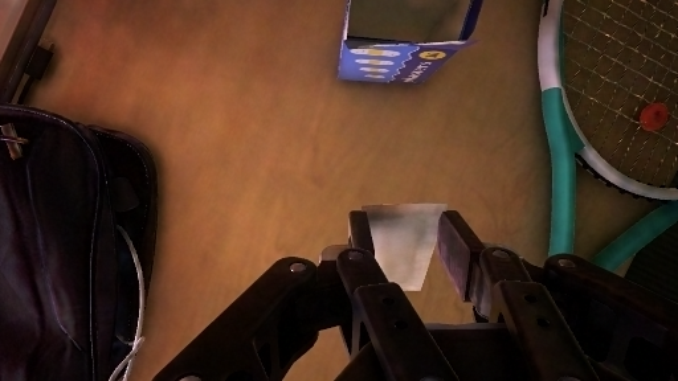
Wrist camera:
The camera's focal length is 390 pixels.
When you look at this photo, can you tell me which of the two, the racket at x=576, y=146 or the point at x=395, y=263, is positioned farther away from the camera that took it?
Answer:
The racket at x=576, y=146
I'd like the distance from the camera to the point at x=237, y=16. Measure in centimeters.
Answer:
About 32.9 cm
Length of the straight line joining the racket at x=576, y=146 and the point at x=629, y=345? Measure in centimeters.
Answer:
About 25.7 cm
Of the point at x=392, y=188 and the point at x=629, y=345, which lies nearer to the camera?
Answer:
The point at x=629, y=345
How far does the point at x=662, y=23 sit from the point at x=395, y=263? Measure in centimeters.
Answer:
About 32.7 cm
Distance, the point at x=333, y=37 to the point at x=392, y=188? Measure in centimeters.
Answer:
About 13.9 cm
